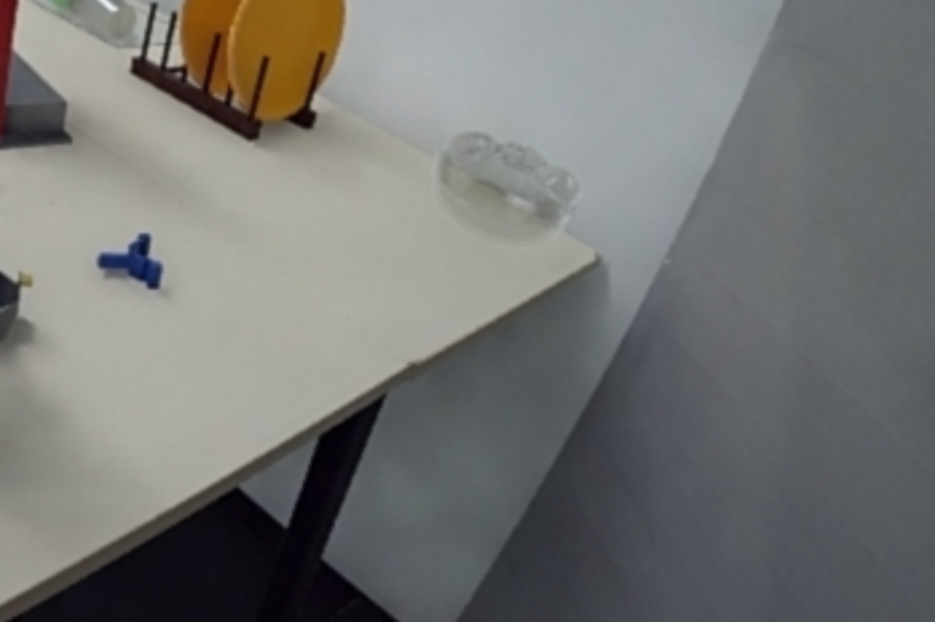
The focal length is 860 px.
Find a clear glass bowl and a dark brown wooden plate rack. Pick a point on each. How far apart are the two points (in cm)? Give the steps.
Clear glass bowl: pixel (505, 180), depth ≈ 97.4 cm
Dark brown wooden plate rack: pixel (215, 111), depth ≈ 95.2 cm
Gap across the image ≈ 34.0 cm
Depth gap = 97.4 − 95.2 = 2.2 cm
Total distance = √(gap across the image² + depth gap²) = √(34.0² + 2.2²) = 34.1 cm
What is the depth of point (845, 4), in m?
0.665
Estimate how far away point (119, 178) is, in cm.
77.7
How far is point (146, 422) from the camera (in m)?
0.511
